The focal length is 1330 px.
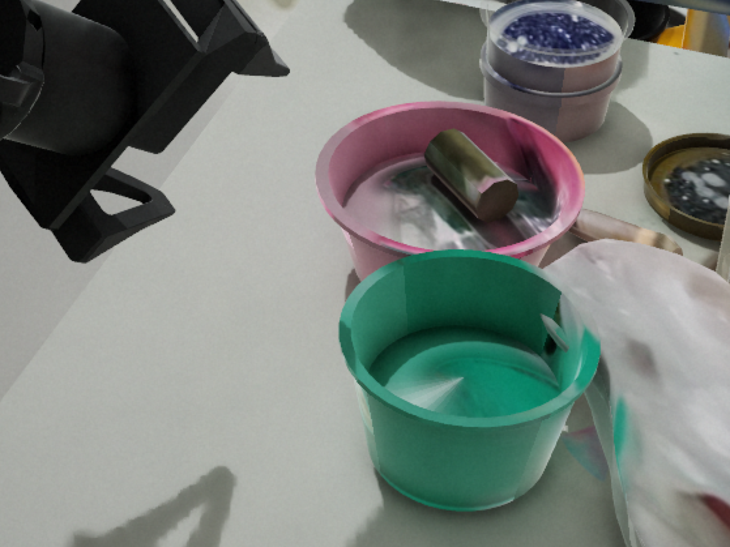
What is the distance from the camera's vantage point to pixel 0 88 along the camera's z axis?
0.468 m

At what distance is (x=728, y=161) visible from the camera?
2.945ft

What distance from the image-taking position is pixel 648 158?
0.884m

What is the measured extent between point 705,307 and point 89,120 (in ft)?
1.109

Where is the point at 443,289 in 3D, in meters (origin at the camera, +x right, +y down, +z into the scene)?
(0.042, 0.008, 0.707)

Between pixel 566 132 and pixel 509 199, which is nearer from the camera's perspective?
pixel 509 199

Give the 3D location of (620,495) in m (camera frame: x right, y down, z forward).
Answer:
(0.120, 0.104, 0.623)

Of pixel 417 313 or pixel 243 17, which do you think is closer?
pixel 243 17

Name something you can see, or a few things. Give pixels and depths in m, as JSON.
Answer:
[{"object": "clear round tub", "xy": [550, 62], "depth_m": 0.874}, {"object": "green tub", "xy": [459, 394], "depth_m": 0.667}, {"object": "olive cylinder", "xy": [492, 186], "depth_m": 0.760}]

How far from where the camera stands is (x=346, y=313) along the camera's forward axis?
2.169 feet

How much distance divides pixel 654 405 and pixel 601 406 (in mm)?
31

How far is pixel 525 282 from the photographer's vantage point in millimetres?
694

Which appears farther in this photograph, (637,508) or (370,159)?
(370,159)

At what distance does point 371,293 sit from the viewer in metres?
0.680

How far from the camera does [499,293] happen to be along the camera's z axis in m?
0.705

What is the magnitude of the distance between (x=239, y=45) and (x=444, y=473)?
0.230 meters

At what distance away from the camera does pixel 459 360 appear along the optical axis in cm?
68.7

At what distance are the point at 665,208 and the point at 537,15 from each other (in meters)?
0.171
